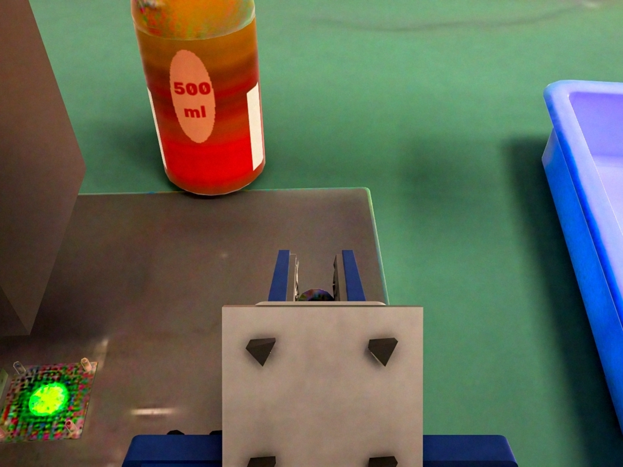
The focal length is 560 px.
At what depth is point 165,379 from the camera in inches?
11.52

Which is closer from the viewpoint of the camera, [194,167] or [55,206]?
[55,206]

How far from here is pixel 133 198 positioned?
15.33 inches

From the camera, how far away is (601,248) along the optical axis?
0.281m

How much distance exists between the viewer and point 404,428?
2.97 inches

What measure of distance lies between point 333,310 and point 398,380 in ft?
0.042

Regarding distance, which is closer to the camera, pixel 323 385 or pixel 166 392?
pixel 323 385

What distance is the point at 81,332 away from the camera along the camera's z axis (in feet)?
1.024

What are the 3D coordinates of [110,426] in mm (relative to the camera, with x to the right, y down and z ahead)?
(-98, 94, 275)

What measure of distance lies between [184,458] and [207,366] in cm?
20.5

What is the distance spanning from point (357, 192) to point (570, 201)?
13.9 cm

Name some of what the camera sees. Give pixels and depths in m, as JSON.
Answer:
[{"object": "fixture", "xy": [32, 418], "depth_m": 0.276}, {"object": "drink bottle", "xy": [206, 121], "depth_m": 0.345}]

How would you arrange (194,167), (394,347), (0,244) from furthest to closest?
(194,167)
(0,244)
(394,347)

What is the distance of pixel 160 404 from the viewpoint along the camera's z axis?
11.14 inches

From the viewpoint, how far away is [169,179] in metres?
0.393

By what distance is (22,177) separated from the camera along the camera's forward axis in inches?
6.69

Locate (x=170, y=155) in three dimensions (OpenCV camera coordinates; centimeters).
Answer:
(-9.4, -5.2, 37.2)

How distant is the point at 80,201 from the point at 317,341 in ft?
1.156
